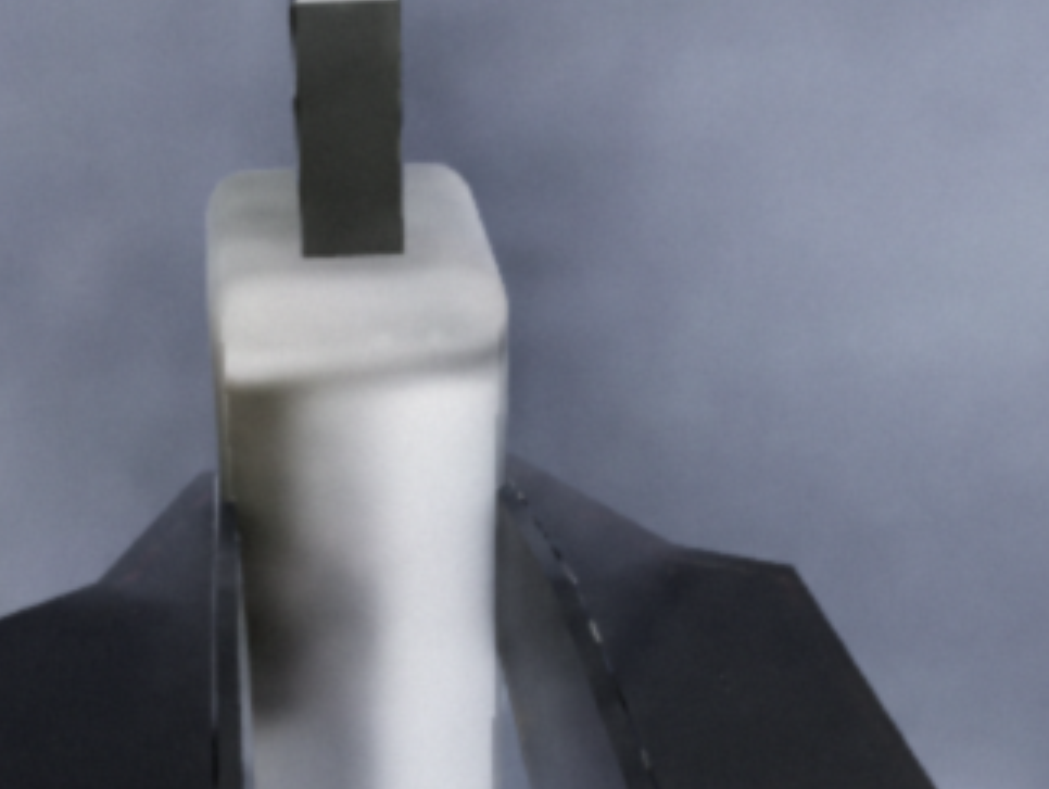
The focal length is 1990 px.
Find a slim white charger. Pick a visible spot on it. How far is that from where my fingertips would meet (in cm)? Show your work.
Where the fingertips would meet: pixel (355, 496), depth ≈ 13.8 cm
Slim white charger: pixel (408, 301), depth ≈ 11.6 cm
Forward = object depth − fingertip depth = 11.6 − 13.8 = -2.2 cm
Right of the fingertips ≈ 0.2 cm
Down from the fingertips ≈ -1.4 cm
Distance = √(forward² + right² + down²) = √((-2.2)² + 0.2² + (-1.4)²) = 2.6 cm
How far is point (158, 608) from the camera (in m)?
0.101
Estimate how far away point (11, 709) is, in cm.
9.3
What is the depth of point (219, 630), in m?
0.099
